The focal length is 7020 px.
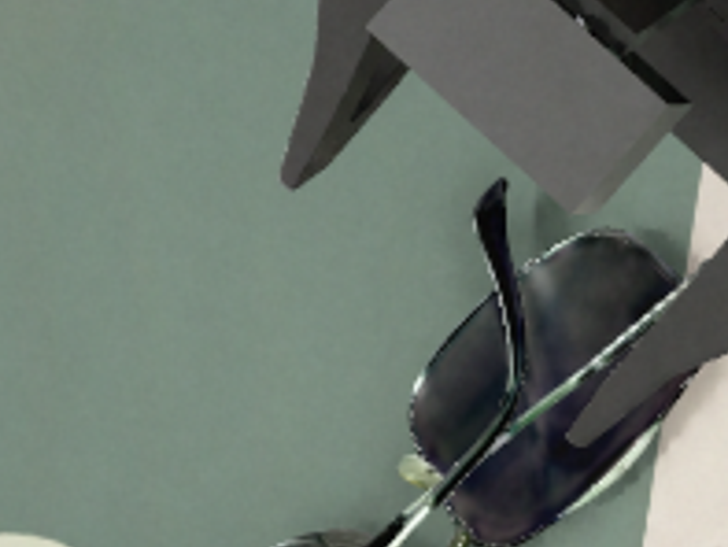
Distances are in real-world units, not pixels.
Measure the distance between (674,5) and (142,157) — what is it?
27.1cm

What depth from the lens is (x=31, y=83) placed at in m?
1.317

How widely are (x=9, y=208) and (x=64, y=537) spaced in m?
0.063

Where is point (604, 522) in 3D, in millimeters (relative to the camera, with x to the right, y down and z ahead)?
(45, 46, 1301)

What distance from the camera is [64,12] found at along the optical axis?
132.0 centimetres

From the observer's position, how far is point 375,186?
4.307 ft

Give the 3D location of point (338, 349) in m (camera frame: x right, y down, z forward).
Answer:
(-0.005, 0.014, 1.307)

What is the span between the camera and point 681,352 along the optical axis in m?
1.144

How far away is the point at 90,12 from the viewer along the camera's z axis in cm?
132.0

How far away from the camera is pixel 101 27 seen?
1.319 meters

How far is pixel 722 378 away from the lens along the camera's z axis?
51.39 inches

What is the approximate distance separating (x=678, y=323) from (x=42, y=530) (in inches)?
7.84

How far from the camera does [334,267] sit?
1.310 meters

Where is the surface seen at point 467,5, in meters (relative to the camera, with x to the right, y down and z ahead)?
(0.015, -0.040, 1.048)

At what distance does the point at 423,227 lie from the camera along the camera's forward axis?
131.1 centimetres
